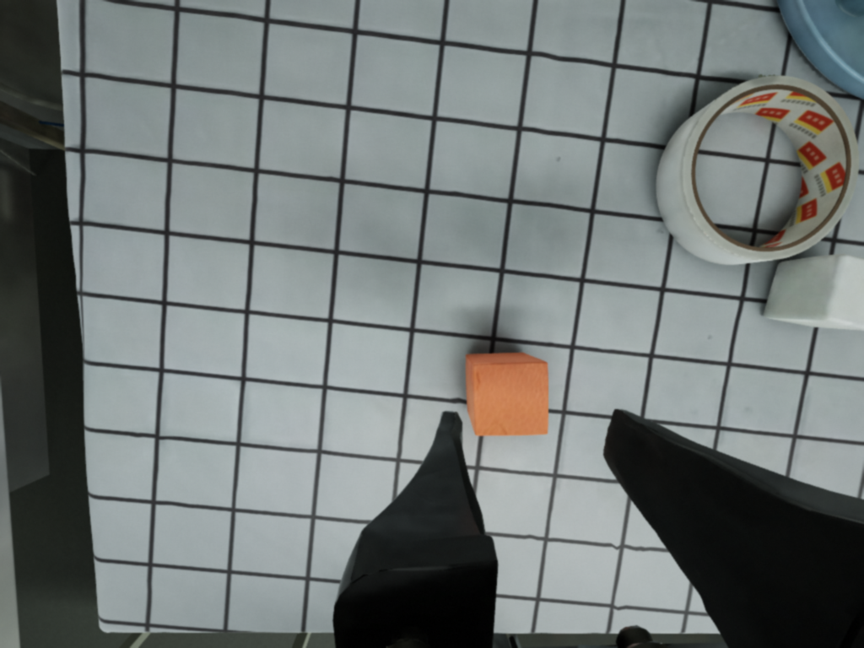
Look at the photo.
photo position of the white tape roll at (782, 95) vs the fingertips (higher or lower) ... higher
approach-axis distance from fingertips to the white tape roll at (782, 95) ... 3 inches
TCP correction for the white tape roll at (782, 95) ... right 5 inches, up 6 inches
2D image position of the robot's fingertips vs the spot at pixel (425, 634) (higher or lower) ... higher
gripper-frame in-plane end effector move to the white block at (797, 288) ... right 6 inches, up 2 inches
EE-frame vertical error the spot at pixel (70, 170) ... up 4 inches
